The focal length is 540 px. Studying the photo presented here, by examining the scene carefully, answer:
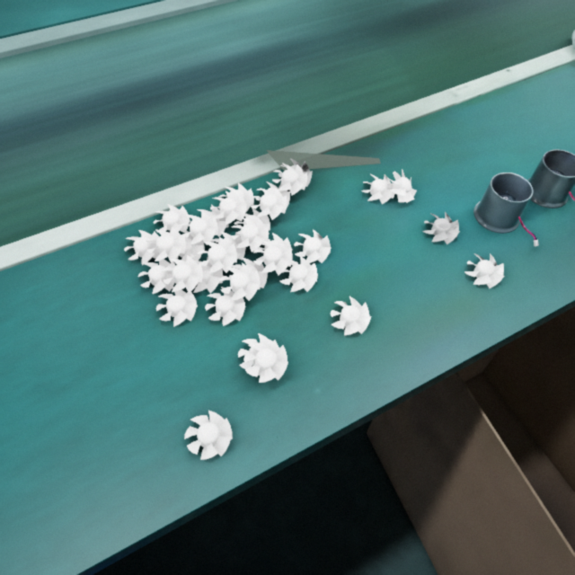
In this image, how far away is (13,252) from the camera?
64.3 cm

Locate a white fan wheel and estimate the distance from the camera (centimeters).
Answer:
(223, 256), 61.7 centimeters

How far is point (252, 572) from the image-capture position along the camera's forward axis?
3.651ft

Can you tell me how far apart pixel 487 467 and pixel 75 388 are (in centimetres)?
59.1

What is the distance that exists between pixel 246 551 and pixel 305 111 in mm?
885

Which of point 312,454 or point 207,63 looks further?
point 312,454

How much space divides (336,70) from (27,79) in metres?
0.491

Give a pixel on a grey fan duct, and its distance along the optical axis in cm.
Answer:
(511, 190), 70.1 cm

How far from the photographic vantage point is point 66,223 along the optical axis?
683 millimetres

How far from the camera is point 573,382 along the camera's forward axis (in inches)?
43.28

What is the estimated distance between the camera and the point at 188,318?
1.978 ft

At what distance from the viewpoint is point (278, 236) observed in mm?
667

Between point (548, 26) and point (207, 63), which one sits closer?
point (207, 63)

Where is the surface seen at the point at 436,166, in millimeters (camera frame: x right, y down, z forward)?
(209, -170, 762)

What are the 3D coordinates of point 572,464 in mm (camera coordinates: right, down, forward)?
(629, 389, 1193)

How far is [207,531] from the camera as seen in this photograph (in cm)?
115.4

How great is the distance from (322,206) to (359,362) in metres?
0.230

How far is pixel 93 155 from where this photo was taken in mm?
755

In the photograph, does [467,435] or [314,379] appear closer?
[314,379]
